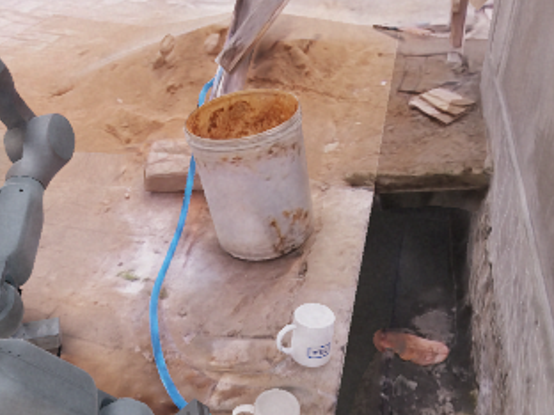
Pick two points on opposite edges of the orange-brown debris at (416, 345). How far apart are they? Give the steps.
Physical span ≈ 21.6 cm
Edge pixels: (375, 334), (448, 354)
Apparent span = √((448 − 375)² + (354 − 334)²) = 76 px
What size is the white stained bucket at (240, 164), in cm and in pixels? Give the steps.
Physical span ≈ 46.7 cm
Edge pixels: (235, 92), (282, 257)
Apparent span = √((282 − 235)² + (257 − 92)²) = 172 px
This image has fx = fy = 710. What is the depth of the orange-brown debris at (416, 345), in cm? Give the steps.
Distance = focal length × physical span / apparent span = 710 × 21.6 / 76 = 201.8 cm
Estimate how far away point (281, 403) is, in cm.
129.2
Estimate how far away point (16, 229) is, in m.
1.167
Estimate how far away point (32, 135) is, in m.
1.303
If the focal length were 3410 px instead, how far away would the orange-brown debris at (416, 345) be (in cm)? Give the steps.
Distance = focal length × physical span / apparent span = 3410 × 21.6 / 76 = 969.2 cm
